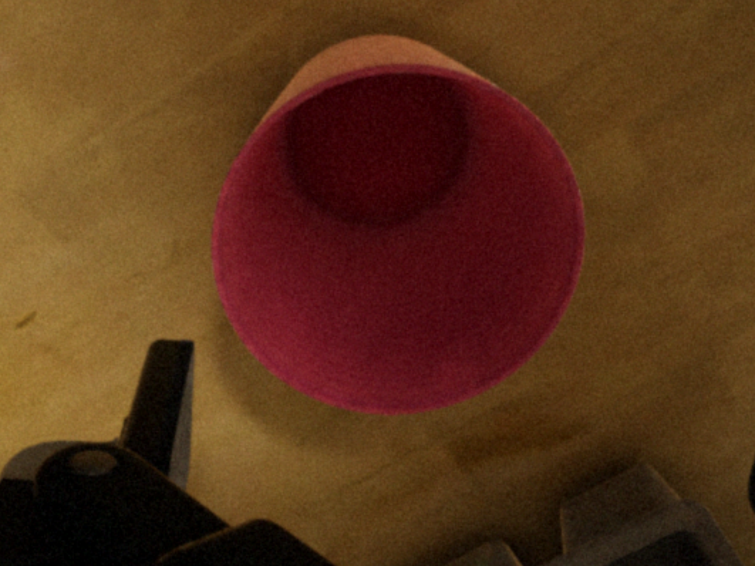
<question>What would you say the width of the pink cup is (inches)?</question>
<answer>3.2 inches.</answer>
